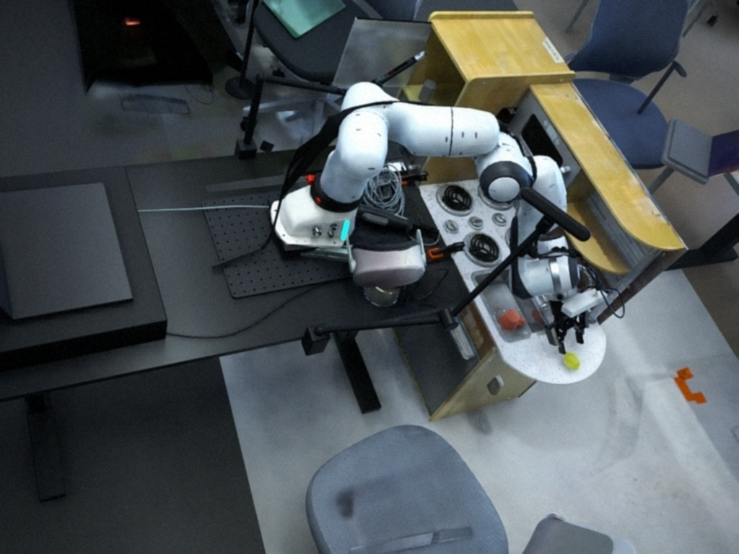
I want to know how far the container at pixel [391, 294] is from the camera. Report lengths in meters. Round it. It's roughly 1.8 m from the lens.
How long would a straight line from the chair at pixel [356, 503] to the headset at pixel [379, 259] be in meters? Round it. The distance is about 0.6 m.
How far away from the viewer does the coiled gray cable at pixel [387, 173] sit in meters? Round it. Its depth is about 2.0 m.
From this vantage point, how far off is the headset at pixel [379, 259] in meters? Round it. Its depth is about 1.7 m.
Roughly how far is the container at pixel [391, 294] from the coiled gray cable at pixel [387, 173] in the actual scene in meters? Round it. They're about 0.4 m apart.
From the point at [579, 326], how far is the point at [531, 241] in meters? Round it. They're about 0.7 m apart.
